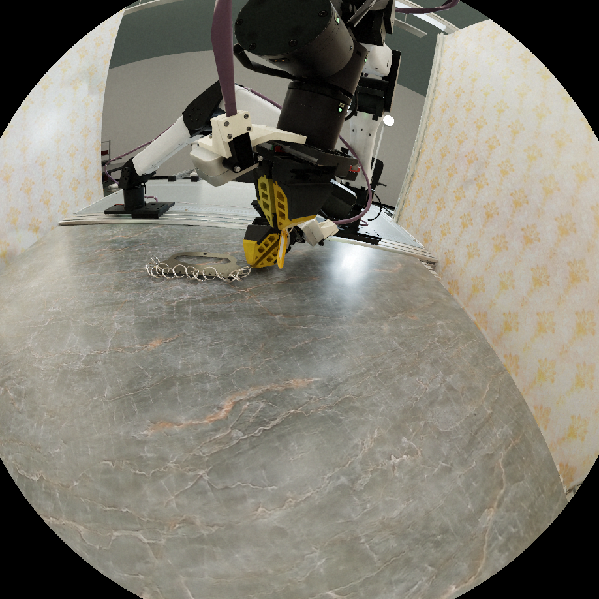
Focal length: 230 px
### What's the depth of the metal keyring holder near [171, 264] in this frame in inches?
13.6

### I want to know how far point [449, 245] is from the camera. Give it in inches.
23.2

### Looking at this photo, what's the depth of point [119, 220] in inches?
19.1

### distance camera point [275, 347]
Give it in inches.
10.2

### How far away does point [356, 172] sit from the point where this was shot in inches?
7.5

